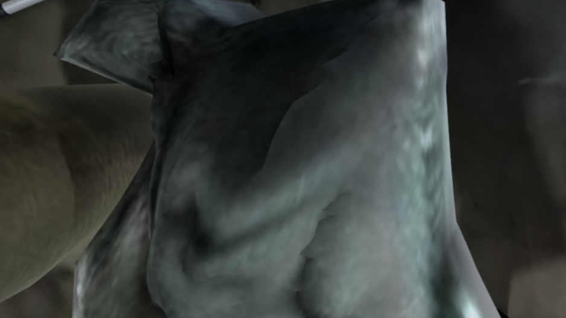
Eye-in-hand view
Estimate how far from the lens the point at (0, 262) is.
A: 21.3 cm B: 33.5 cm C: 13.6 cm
C: 13.6 cm
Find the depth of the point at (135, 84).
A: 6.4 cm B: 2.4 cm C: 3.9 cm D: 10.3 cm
D: 10.3 cm
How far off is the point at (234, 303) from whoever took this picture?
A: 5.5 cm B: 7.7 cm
B: 7.7 cm
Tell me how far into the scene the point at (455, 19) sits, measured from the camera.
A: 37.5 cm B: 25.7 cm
A: 37.5 cm
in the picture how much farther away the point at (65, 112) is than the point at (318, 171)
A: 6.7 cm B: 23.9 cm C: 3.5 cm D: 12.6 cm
D: 12.6 cm
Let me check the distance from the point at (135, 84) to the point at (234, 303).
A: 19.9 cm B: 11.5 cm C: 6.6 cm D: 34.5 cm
C: 6.6 cm
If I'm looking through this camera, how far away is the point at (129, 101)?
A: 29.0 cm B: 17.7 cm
A: 29.0 cm
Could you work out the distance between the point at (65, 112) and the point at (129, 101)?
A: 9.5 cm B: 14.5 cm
A: 9.5 cm
